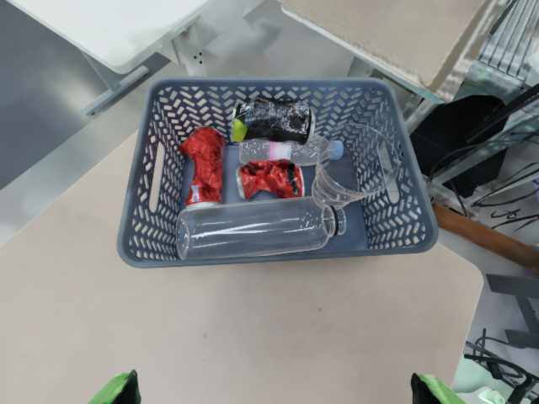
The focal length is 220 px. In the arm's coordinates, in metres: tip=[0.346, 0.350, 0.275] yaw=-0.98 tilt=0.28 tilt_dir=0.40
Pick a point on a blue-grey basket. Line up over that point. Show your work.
Blue-grey basket: pixel (350, 245)
Going straight down, the gripper lands at: (261, 312)
Error right in the image ≈ 0.135 m
Error up in the image ≈ 0.091 m
Image right, in the arm's axes = (cos(yaw), sin(yaw)) = (cos(-0.98), sin(-0.98)) = (0.557, -0.830)
Image up, in the arm's axes = (-sin(yaw), cos(yaw)) = (0.830, 0.557)
Move = error right × image right + error up × image up = 0.135 × (0.557, -0.830) + 0.091 × (0.830, 0.557) = (0.151, -0.061) m
Target = tip + move = (0.346, 0.350) + (0.151, -0.061) = (0.497, 0.289) m
Distance to move = √(0.151² + (-0.061)²) = 0.163 m
Lined up already (within 0.02 m)? 0.163 ≥ 0.02, so no
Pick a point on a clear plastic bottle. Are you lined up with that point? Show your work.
Clear plastic bottle: pixel (253, 239)
Going straight down, the gripper lands at: (261, 312)
Error right in the image ≈ -0.013 m
Error up in the image ≈ 0.085 m
Image right, in the arm's axes = (cos(yaw), sin(yaw)) = (cos(-0.98), sin(-0.98)) = (0.557, -0.830)
Image up, in the arm's axes = (-sin(yaw), cos(yaw)) = (0.830, 0.557)
Move = error right × image right + error up × image up = -0.013 × (0.557, -0.830) + 0.085 × (0.830, 0.557) = (0.063, 0.058) m
Target = tip + move = (0.346, 0.350) + (0.063, 0.058) = (0.409, 0.408) m
Distance to move = √(0.063² + 0.058²) = 0.086 m
Lined up (within 0.02 m)? 0.086 ≥ 0.02, so no
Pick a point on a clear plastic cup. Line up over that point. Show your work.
Clear plastic cup: pixel (354, 146)
Going straight down, the gripper lands at: (261, 312)
Error right in the image ≈ 0.123 m
Error up in the image ≈ 0.210 m
Image right, in the arm's axes = (cos(yaw), sin(yaw)) = (cos(-0.98), sin(-0.98)) = (0.557, -0.830)
Image up, in the arm's axes = (-sin(yaw), cos(yaw)) = (0.830, 0.557)
Move = error right × image right + error up × image up = 0.123 × (0.557, -0.830) + 0.210 × (0.830, 0.557) = (0.243, 0.015) m
Target = tip + move = (0.346, 0.350) + (0.243, 0.015) = (0.589, 0.365) m
Distance to move = √(0.243² + 0.015²) = 0.243 m
Lined up already (within 0.02 m)? 0.243 ≥ 0.02, so no
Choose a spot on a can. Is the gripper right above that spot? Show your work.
Can: pixel (267, 119)
Going straight down, the gripper lands at: (261, 312)
Error right in the image ≈ 0.003 m
Error up in the image ≈ 0.241 m
Image right, in the arm's axes = (cos(yaw), sin(yaw)) = (cos(-0.98), sin(-0.98)) = (0.557, -0.830)
Image up, in the arm's axes = (-sin(yaw), cos(yaw)) = (0.830, 0.557)
Move = error right × image right + error up × image up = 0.003 × (0.557, -0.830) + 0.241 × (0.830, 0.557) = (0.202, 0.132) m
Target = tip + move = (0.346, 0.350) + (0.202, 0.132) = (0.548, 0.482) m
Distance to move = √(0.202² + 0.132²) = 0.241 m
Lined up (within 0.02 m)? 0.241 ≥ 0.02, so no
